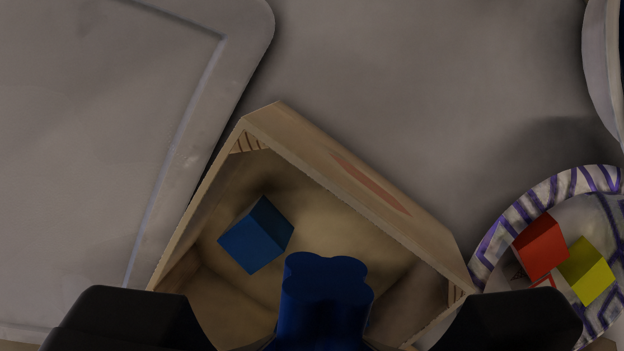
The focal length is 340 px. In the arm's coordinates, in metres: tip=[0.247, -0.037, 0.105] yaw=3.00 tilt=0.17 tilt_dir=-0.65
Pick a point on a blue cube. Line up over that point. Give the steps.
Blue cube: at (257, 227)
Spot straight below the gripper: (330, 262)
Gap right in the image: about -0.036 m
Gap up in the image: about 0.036 m
Image right, in the arm's axes = (cos(yaw), sin(yaw)) = (cos(3.00), sin(3.00)) = (-0.990, 0.141)
Image up, in the arm's axes = (-sin(yaw), cos(yaw)) = (-0.141, -0.990)
Move = gap right * image right + gap up * image up = -0.036 * (-0.990, 0.141) + 0.036 * (-0.141, -0.990) = (0.031, -0.041) m
Goal = tip + move = (0.247, -0.037) + (0.031, -0.041) = (0.278, -0.078) m
Distance to move = sqrt(0.031^2 + (-0.041)^2) = 0.051 m
Lined up to begin with (within 0.02 m)? 0.051 >= 0.02, so no
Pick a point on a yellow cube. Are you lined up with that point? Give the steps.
Yellow cube: at (591, 278)
Spot straight below the gripper: (330, 262)
Gap right in the image: about 0.173 m
Gap up in the image: about 0.013 m, after correcting for the viewing angle (in raw pixels, the point is below the landing spot)
Image right, in the arm's axes = (cos(yaw), sin(yaw)) = (cos(3.00), sin(3.00)) = (-0.990, 0.141)
Image up, in the arm's axes = (-sin(yaw), cos(yaw)) = (-0.141, -0.990)
Move = gap right * image right + gap up * image up = 0.173 * (-0.990, 0.141) + 0.013 * (-0.141, -0.990) = (-0.173, 0.012) m
Goal = tip + move = (0.247, -0.037) + (-0.173, 0.012) = (0.074, -0.025) m
Distance to move = sqrt((-0.173)^2 + 0.012^2) = 0.173 m
Lined up (within 0.02 m)? 0.173 >= 0.02, so no
